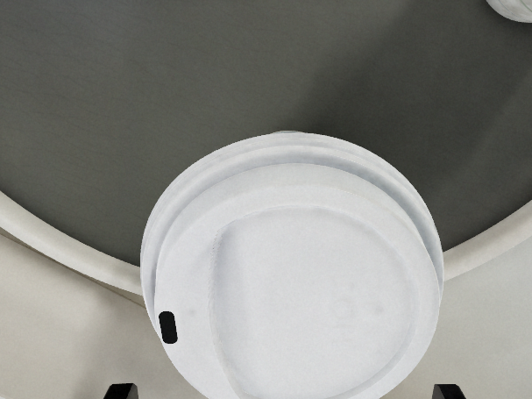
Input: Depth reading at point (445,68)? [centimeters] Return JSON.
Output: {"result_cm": 20.9}
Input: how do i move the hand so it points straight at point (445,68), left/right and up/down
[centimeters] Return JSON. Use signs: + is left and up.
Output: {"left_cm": -8.4, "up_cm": 9.3}
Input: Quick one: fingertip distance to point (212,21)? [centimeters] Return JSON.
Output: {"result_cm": 16.5}
